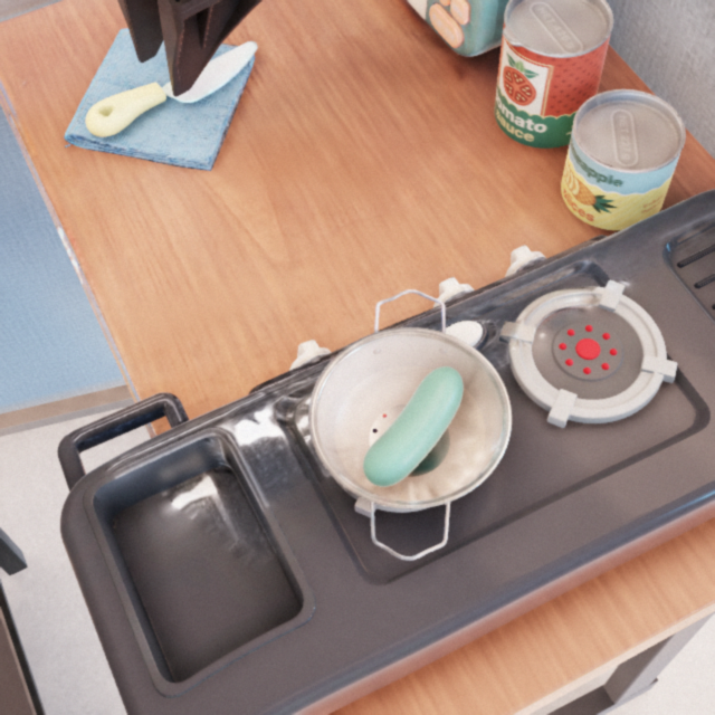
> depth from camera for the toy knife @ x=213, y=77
703 millimetres or so.
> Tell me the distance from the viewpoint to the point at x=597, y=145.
Looks like 612 millimetres.
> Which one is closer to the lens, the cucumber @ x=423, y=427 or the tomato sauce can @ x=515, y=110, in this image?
The cucumber is closer.
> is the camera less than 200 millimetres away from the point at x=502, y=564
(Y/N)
N
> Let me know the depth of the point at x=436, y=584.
That's 485 millimetres.
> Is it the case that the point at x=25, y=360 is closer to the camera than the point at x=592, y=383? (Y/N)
N
